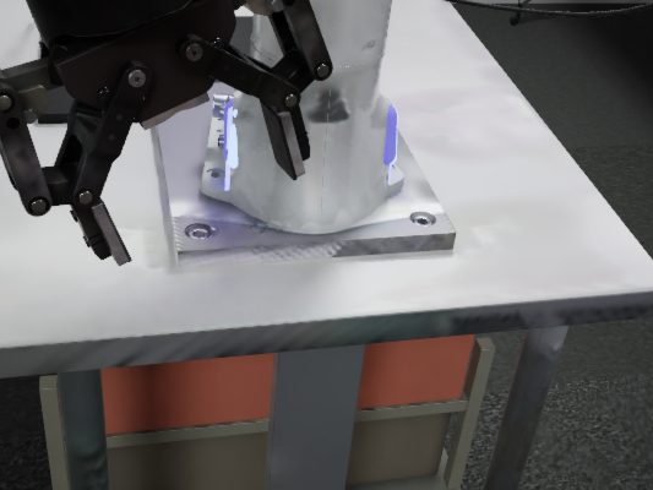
Operator: Of the spot at column 425, row 58 and the spot at column 4, row 212, which sits deeper in the scene?
Robot: the spot at column 425, row 58
Operator: How far does the spot at column 573, row 201 lie from the point of view of this shot?
Robot: 91.0 cm
Operator: Depth-wise, which is further back, the spot at column 238, row 76 or the spot at column 119, row 446?
Robot: the spot at column 119, row 446
Operator: How far from the camera would you say the spot at column 537, row 277 is?
Robot: 80.5 cm
Operator: Could you estimate how far the spot at column 298, row 473 is from the camera?
Robot: 91.8 cm
